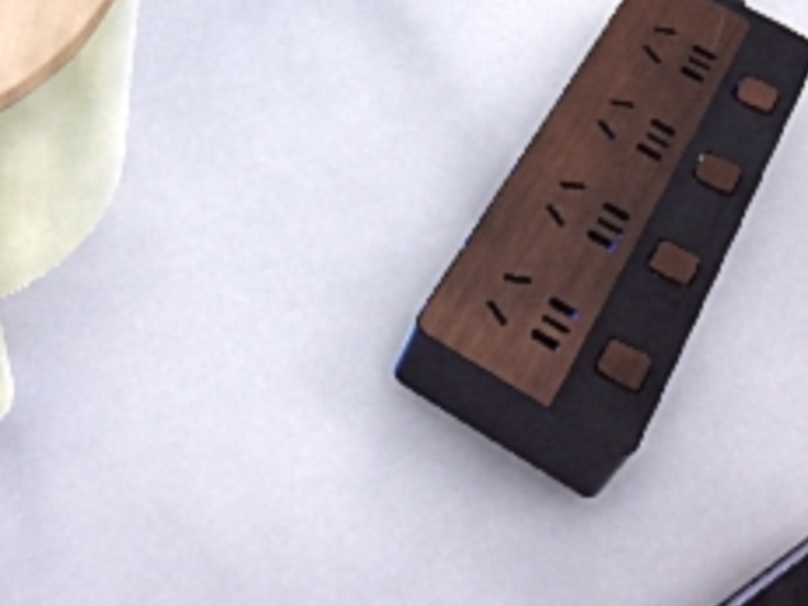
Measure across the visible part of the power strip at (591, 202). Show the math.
Real size ≈ 6.8 cm
Opposite edges: (519, 157), (716, 280)
Size in the image = √((716 − 519)² + (280 − 157)²) = 232 px
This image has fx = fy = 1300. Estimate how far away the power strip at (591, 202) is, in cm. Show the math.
Distance = focal length × real size ÷ size in the image = 1300 × 6.8 ÷ 232 = 38.1 cm
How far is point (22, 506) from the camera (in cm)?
33.6
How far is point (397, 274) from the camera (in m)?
0.403
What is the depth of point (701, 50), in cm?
45.0
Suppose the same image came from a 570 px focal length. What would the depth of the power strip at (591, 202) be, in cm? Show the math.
Distance = focal length × real size ÷ size in the image = 570 × 6.8 ÷ 232 = 16.7 cm
